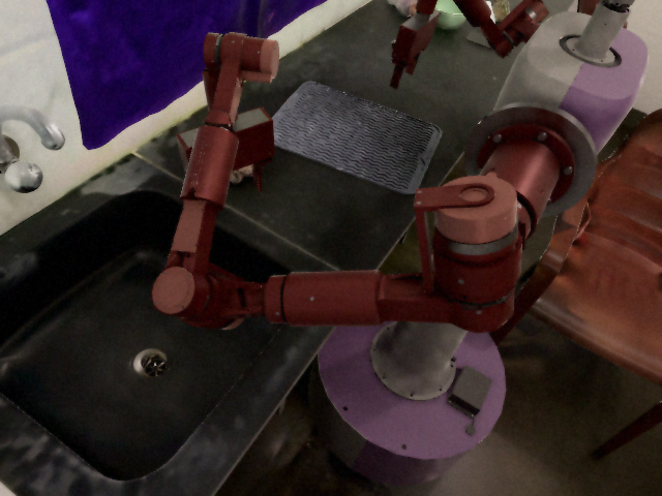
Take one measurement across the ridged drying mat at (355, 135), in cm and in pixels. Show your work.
Real span ≈ 40.4 cm
Endpoints: (279, 108), (429, 163)
Span in pixels = √((429 − 279)² + (163 − 108)²) = 160 px
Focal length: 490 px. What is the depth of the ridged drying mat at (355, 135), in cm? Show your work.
Distance from the camera = focal length × real span / span in pixels = 490 × 40.4 / 160 = 123.7 cm
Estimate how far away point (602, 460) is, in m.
1.656
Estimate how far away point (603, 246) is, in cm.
173.0
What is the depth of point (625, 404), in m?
1.807
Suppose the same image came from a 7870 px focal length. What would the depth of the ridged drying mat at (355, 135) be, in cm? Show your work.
Distance from the camera = focal length × real span / span in pixels = 7870 × 40.4 / 160 = 1987.2 cm
